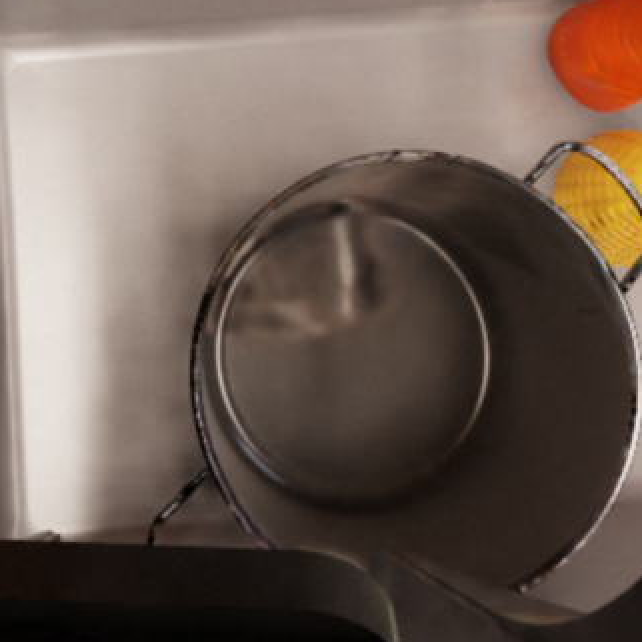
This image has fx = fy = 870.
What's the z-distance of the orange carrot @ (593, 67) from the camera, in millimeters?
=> Its depth is about 236 mm.
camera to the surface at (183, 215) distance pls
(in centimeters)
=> 24.3 cm.
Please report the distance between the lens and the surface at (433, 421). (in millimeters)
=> I'd say 256 mm.
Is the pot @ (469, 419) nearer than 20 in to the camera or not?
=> yes
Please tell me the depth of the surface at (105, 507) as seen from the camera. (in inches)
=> Approximately 9.6 in.
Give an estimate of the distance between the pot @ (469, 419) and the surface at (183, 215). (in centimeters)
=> Just about 9.7 cm.
